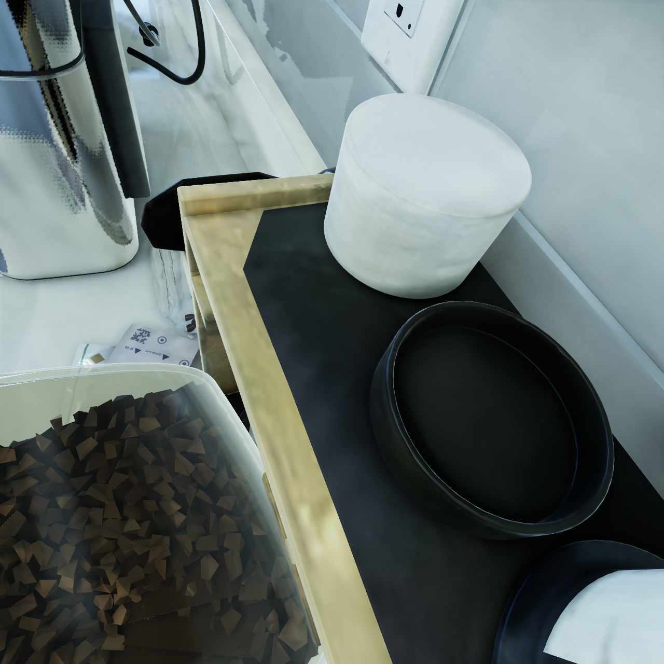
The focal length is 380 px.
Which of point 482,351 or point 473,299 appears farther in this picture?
point 473,299

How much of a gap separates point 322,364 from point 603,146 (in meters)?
0.128

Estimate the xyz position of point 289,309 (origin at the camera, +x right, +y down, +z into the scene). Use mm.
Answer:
(-15, -8, 135)

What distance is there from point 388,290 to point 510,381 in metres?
0.052

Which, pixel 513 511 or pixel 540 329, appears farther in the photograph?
pixel 540 329

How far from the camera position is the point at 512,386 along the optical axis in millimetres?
128

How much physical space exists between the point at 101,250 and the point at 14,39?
15.6 cm

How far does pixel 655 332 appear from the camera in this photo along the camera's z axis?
137 mm

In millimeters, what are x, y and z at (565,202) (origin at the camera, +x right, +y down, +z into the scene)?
(94, -53, 155)

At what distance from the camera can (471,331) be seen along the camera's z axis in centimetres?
13.7

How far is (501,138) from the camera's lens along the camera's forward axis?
13.6 cm

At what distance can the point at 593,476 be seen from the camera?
0.352 feet

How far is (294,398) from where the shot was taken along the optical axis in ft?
0.386

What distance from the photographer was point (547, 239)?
0.166 meters

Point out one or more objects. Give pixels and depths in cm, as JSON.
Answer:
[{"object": "wooden organizer box", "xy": [329, 558], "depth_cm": 9.7}, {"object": "small white container", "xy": [455, 187], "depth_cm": 11.5}, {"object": "black round lid", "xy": [474, 394], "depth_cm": 12.3}]

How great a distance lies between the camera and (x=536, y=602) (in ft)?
0.310

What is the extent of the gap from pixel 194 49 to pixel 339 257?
61.9 cm

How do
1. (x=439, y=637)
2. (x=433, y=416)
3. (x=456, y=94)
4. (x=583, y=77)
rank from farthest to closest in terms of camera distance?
(x=456, y=94) > (x=583, y=77) > (x=433, y=416) > (x=439, y=637)
